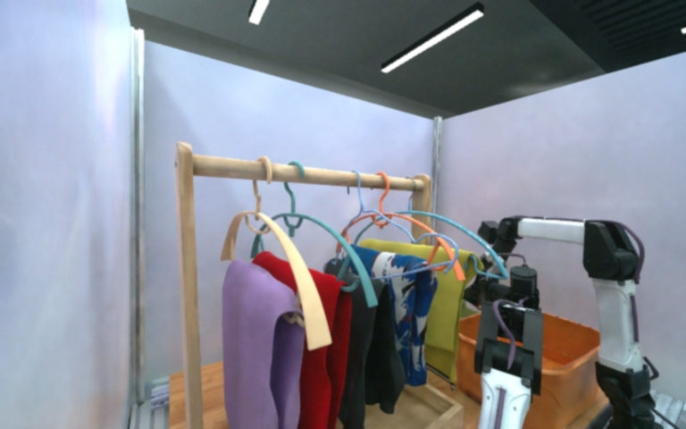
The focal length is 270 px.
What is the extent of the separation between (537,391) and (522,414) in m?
0.049

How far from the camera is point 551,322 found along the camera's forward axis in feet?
2.840

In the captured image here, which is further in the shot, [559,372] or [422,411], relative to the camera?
[422,411]

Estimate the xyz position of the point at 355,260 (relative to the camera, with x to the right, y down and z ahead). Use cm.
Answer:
(1.6, 5.7, 33.8)

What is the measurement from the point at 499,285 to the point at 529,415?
28.7cm

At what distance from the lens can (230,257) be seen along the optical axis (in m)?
0.585

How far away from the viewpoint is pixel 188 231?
351 millimetres

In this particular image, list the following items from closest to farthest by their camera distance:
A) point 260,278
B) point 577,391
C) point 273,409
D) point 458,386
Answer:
1. point 273,409
2. point 260,278
3. point 577,391
4. point 458,386

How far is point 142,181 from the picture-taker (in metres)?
0.714

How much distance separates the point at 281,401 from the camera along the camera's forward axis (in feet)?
1.135

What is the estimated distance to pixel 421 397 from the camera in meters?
0.701

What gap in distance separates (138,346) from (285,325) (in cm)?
63.7

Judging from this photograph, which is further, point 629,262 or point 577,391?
point 577,391

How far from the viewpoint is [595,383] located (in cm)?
69.7

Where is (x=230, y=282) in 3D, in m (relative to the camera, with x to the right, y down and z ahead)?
(-0.195, 0.118, 0.473)

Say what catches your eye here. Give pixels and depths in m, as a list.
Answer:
- light blue hanger (489,250): 0.501 m
- wooden clothes rack (191,355): 0.361 m
- orange hanger (428,229): 0.471 m
- green hanger (291,231): 0.466 m
- cream hanger (318,329): 0.289 m

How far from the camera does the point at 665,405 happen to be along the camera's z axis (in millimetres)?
715

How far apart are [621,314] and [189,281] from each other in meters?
0.849
